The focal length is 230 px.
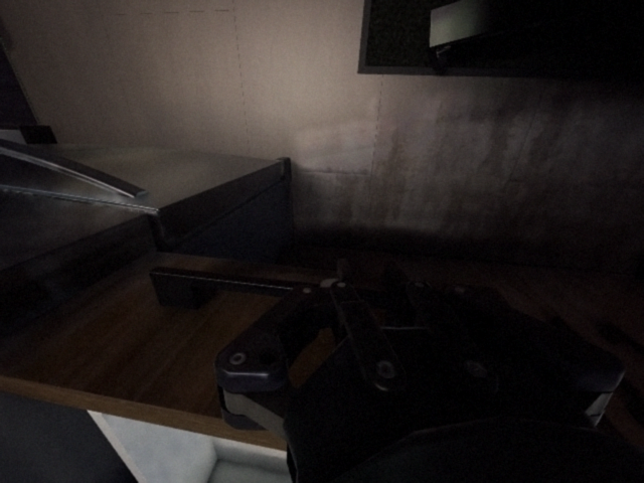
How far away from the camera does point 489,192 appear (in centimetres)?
79.8

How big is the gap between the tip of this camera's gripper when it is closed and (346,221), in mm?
765

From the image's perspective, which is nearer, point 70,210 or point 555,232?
point 70,210

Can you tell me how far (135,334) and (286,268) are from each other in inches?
5.29

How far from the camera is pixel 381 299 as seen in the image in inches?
6.29

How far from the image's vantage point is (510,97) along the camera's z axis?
0.678 m

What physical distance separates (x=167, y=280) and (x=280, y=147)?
2.484ft

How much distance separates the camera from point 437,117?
727 millimetres

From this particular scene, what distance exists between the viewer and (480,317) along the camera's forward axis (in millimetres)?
114

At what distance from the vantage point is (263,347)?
8.0 centimetres

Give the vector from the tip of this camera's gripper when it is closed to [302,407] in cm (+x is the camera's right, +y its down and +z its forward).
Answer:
(-3.6, 2.3, -10.7)

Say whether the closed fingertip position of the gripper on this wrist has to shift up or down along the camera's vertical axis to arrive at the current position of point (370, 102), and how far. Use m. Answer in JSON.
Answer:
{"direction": "up", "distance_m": 0.466}

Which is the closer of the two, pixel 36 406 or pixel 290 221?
pixel 36 406

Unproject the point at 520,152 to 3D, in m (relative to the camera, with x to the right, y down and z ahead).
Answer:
(0.632, -0.283, 0.734)

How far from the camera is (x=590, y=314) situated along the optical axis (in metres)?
0.590

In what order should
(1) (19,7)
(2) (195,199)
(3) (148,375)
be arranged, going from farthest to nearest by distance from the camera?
(1) (19,7) → (2) (195,199) → (3) (148,375)

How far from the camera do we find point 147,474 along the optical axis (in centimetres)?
24.6

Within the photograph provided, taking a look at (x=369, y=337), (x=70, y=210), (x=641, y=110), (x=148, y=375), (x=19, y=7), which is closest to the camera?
(x=369, y=337)

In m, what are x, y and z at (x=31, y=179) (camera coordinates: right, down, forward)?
(-0.442, -0.094, 0.352)

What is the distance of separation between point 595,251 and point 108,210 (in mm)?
1356

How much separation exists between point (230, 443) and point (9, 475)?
0.805ft

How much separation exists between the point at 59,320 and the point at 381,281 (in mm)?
270

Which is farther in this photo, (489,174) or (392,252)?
(392,252)

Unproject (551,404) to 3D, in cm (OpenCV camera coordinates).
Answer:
(6.4, 4.5, 6.4)

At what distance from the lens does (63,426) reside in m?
0.219

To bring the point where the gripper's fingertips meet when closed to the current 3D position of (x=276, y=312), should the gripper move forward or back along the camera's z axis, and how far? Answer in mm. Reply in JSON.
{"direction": "back", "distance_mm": 70}

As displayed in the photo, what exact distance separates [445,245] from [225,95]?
38.16 inches
